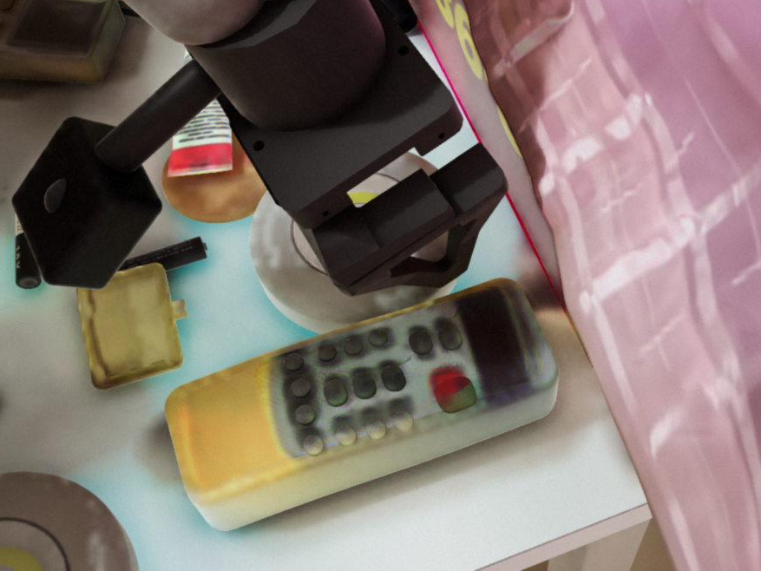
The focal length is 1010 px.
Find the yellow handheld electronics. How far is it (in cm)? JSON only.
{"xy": [479, 373], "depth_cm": 37.8}
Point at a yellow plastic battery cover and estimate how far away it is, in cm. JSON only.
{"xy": [134, 312], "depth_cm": 41.8}
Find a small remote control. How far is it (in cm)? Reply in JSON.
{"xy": [22, 36], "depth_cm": 49.0}
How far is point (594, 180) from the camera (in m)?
0.33
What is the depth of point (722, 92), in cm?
27.4
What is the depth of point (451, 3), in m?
0.45
